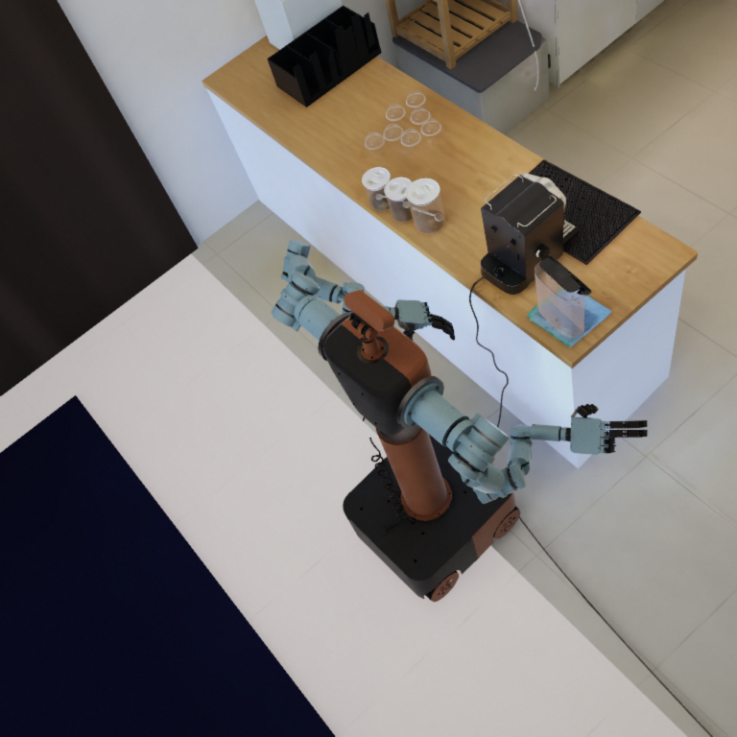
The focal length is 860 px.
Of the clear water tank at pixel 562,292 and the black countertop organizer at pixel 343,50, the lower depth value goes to the clear water tank.
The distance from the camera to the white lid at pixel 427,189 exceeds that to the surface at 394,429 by 0.58 meters.
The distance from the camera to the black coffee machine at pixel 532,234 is 2.77 meters.
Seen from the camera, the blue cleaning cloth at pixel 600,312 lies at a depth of 2.86 meters.
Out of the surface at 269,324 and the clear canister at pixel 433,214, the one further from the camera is the surface at 269,324.
